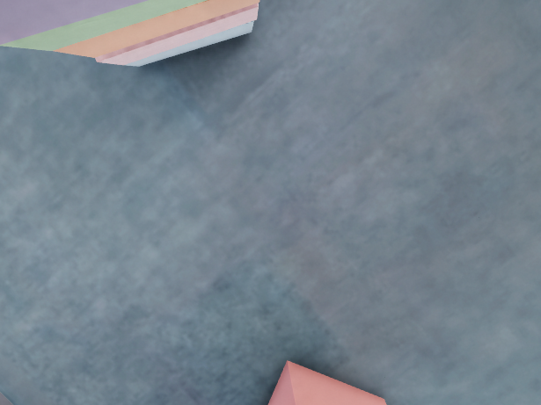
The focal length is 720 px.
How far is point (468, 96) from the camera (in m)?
0.429
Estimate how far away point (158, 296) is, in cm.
46.7
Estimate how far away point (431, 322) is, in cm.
47.2
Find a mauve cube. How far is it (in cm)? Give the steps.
Pixel: (155, 43)
Edge pixels: (104, 63), (257, 11)
Span in the image = √((257 − 104)² + (63 − 11)²) = 162 px
Real span ≈ 6.9 cm
Distance = focal length × real span ÷ span in the image = 720 × 6.9 ÷ 162 = 30.7 cm
